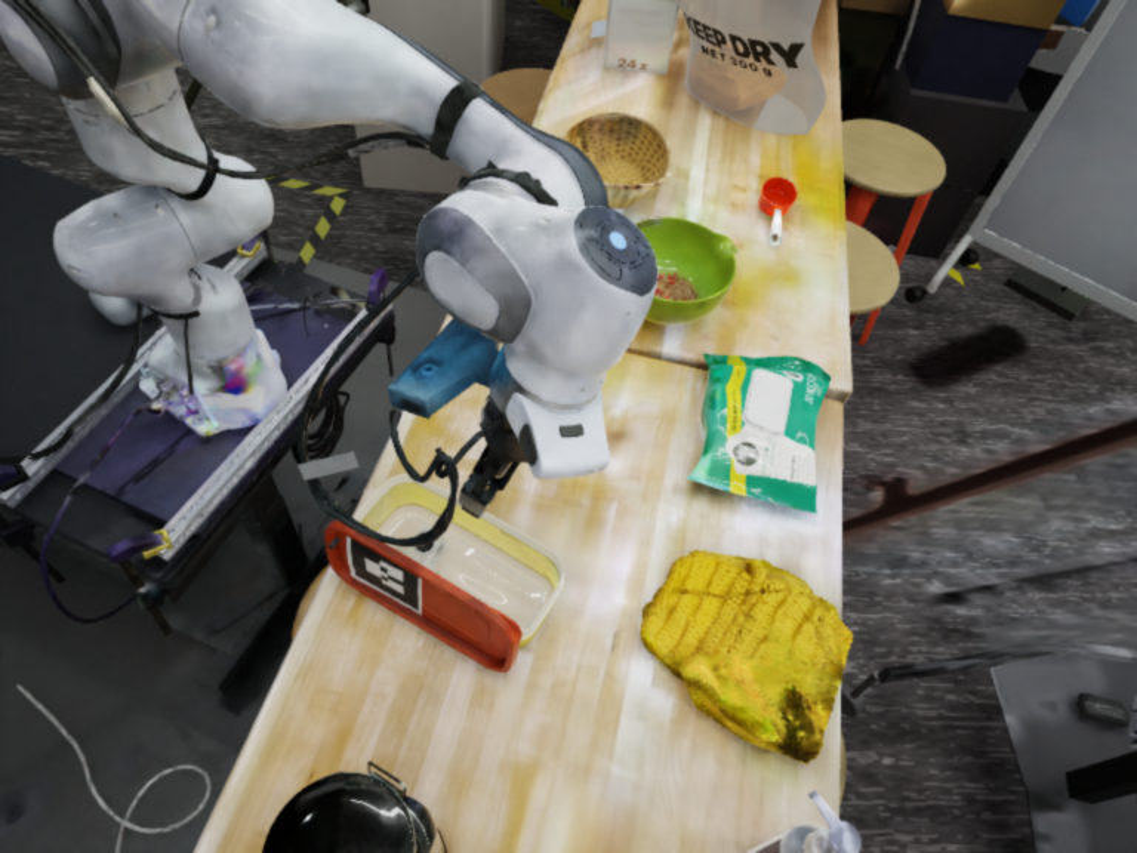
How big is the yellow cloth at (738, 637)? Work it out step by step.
True span ≈ 21.6 cm
Endpoints: (662, 586), (834, 701)
Span in the image = √((834 − 662)² + (701 − 586)²) = 207 px
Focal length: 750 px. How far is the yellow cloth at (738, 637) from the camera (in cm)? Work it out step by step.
Depth = focal length × true span ÷ span in the image = 750 × 21.6 ÷ 207 = 78.3 cm
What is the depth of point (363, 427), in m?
2.17
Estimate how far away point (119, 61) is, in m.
0.61
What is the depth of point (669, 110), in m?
1.51
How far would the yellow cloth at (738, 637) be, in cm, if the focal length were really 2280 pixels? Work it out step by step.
Depth = focal length × true span ÷ span in the image = 2280 × 21.6 ÷ 207 = 237.9 cm
